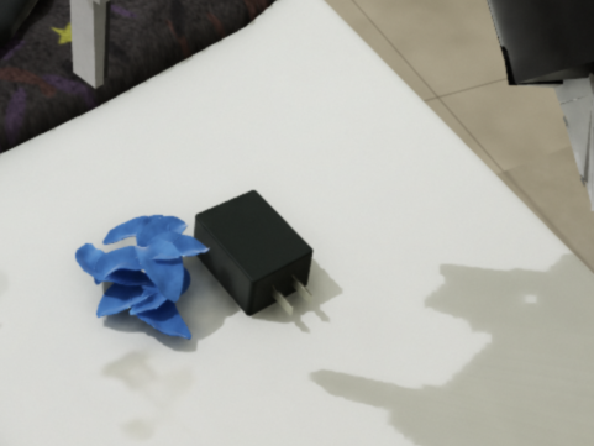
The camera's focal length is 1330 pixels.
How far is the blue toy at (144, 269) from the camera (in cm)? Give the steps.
True size: about 5.8 cm
Opposite edges: (75, 255), (191, 280)
Size in the image = sqrt((191 - 75)^2 + (280 - 255)^2) = 119 px
Distance from the camera = focal length * true size / size in the image = 1330 * 5.8 / 119 = 64.8 cm
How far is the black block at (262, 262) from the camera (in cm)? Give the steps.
True size: about 5.8 cm
Opposite edges: (215, 206), (290, 294)
Size in the image = sqrt((290 - 215)^2 + (294 - 206)^2) = 116 px
Distance from the camera = focal length * true size / size in the image = 1330 * 5.8 / 116 = 66.5 cm
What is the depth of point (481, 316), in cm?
67.7
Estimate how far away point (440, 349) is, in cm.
65.6
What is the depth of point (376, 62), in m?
0.832
